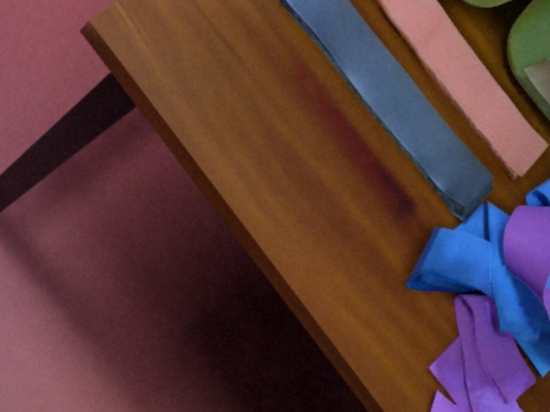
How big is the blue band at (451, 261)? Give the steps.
True size ≈ 5.7 cm
Edge pixels: (449, 291), (455, 230)
Size in pixels = √((455 − 449)² + (291 − 230)²) = 61 px
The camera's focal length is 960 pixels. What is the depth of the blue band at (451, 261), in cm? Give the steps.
Distance from the camera = focal length × true size / size in pixels = 960 × 5.7 / 61 = 89.7 cm
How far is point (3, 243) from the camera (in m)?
1.48
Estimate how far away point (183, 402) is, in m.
1.56
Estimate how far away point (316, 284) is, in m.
0.84
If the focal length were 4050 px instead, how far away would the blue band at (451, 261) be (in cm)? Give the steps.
Distance from the camera = focal length × true size / size in pixels = 4050 × 5.7 / 61 = 378.4 cm
